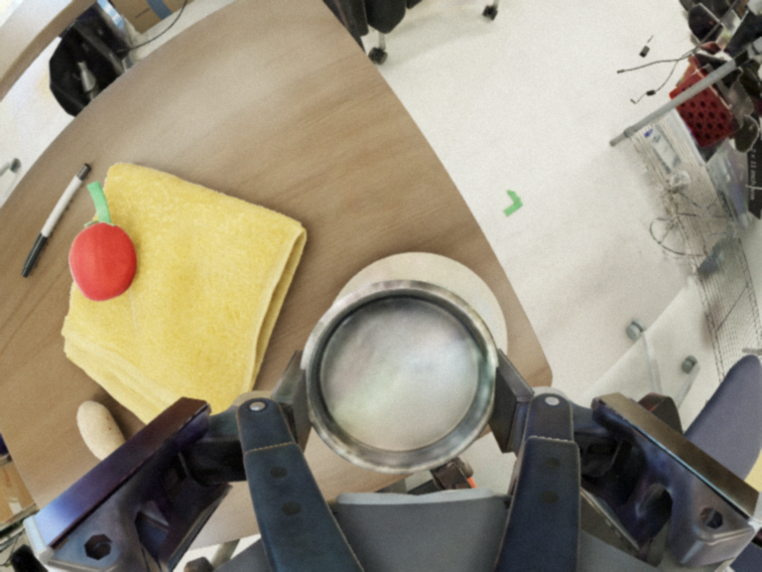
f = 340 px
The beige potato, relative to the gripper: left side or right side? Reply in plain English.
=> Hmm, left.
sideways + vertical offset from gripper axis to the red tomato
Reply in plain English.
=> I'd say 6.9 in left and 1.5 in up.
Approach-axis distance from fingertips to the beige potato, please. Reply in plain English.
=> That'd be 1.6 in.
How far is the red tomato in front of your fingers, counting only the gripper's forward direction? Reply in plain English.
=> About 1.4 in along the axis.
